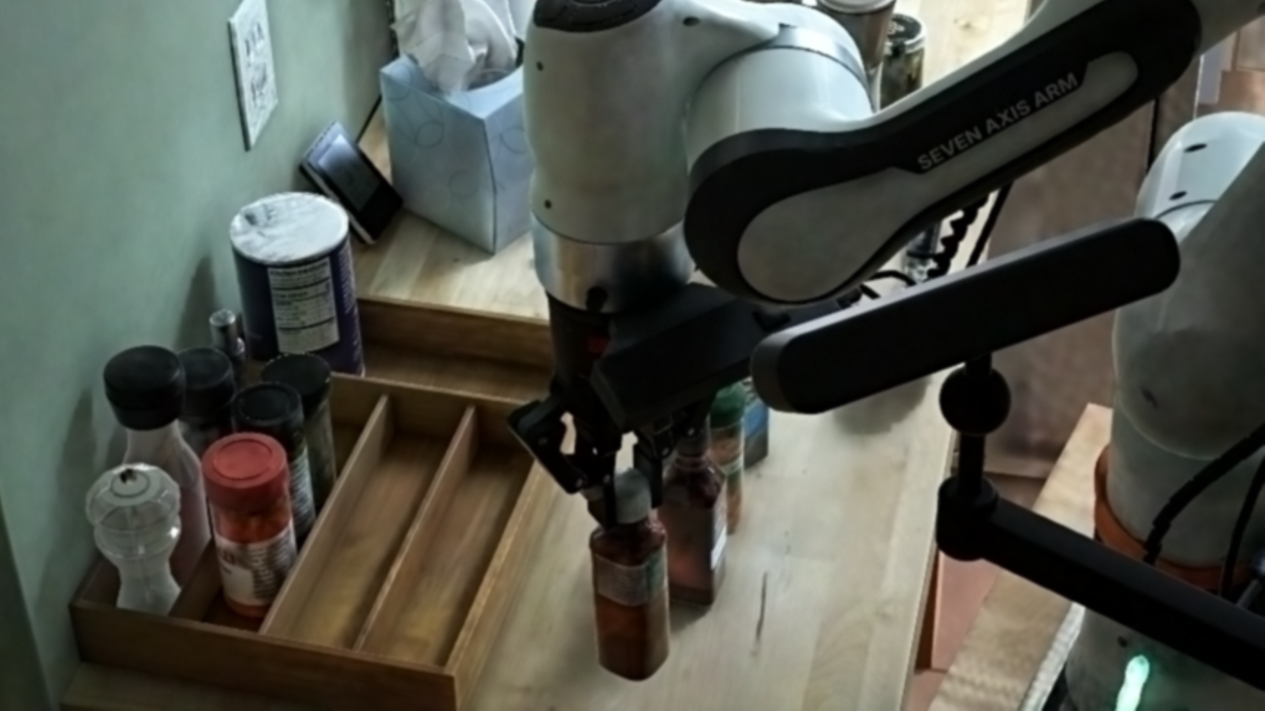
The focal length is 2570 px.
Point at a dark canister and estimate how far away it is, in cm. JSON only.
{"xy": [290, 279], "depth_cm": 180.2}
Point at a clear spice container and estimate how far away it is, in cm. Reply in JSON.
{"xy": [146, 589], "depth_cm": 165.7}
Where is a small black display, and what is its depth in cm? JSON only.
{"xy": [325, 163], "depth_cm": 202.9}
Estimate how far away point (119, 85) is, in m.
1.658
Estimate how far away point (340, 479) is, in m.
1.755
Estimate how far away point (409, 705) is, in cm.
162.0
